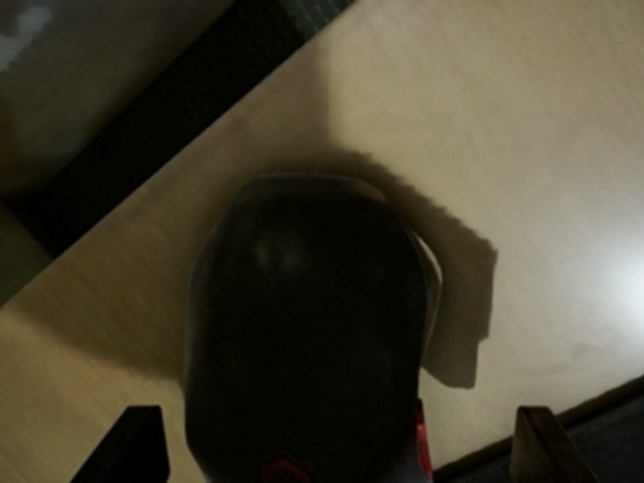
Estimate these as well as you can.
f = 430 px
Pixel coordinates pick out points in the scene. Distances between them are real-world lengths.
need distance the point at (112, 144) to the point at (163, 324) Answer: about 0.955 m
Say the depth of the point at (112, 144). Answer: about 0.971 m
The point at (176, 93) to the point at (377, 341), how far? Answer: about 0.931 m
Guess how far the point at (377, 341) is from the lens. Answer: about 0.092 m
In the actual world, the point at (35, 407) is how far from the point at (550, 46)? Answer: about 0.197 m
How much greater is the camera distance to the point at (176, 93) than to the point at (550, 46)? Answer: about 0.813 m
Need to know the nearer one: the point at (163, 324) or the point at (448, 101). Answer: the point at (448, 101)
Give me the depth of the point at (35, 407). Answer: about 0.161 m
